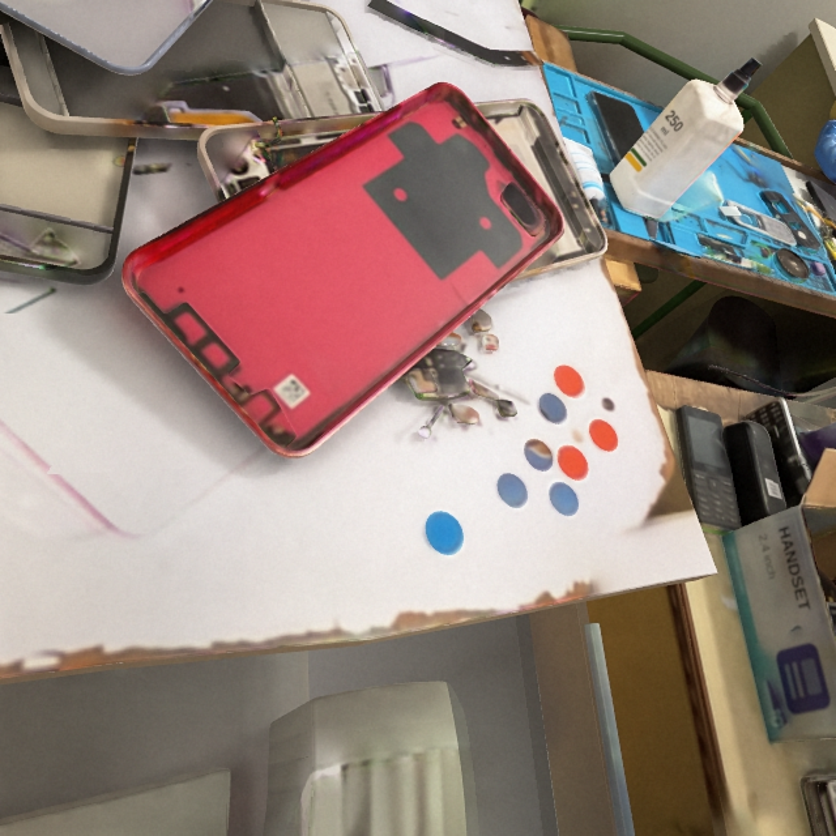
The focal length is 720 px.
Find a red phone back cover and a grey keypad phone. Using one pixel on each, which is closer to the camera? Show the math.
Red phone back cover: at (288, 324), depth ≈ 22.5 cm
Grey keypad phone: at (709, 461), depth ≈ 72.6 cm
Comparison: 22.5 < 72.6
Closer: red phone back cover
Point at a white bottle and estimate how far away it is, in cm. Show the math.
Position in the image: (689, 131)
Opposite edges: (651, 124), (702, 172)
Size in the image = √((702 − 651)² + (172 − 124)²) = 70 px
Physical size ≈ 8.4 cm
Distance from the camera = focal length × physical size ÷ size in the image = 720 × 8.4 ÷ 70 = 86.4 cm
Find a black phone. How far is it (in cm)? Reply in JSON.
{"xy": [754, 477], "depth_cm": 71.5}
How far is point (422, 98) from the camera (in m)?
0.278
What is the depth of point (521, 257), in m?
0.280
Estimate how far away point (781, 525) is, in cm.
64.5
